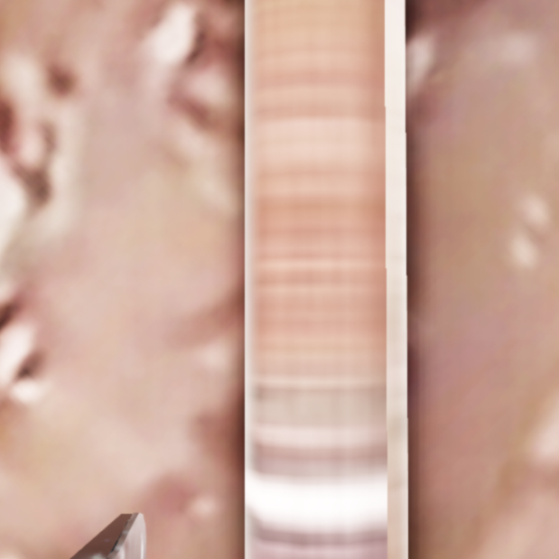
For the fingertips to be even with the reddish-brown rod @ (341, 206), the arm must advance twenty-eight millimetres.
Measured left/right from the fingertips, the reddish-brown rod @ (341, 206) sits four millimetres left.
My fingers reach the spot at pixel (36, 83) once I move forty-eight millimetres left, forty millimetres up and fifty-five millimetres forward.
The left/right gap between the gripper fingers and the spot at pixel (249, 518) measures sixteen millimetres left.
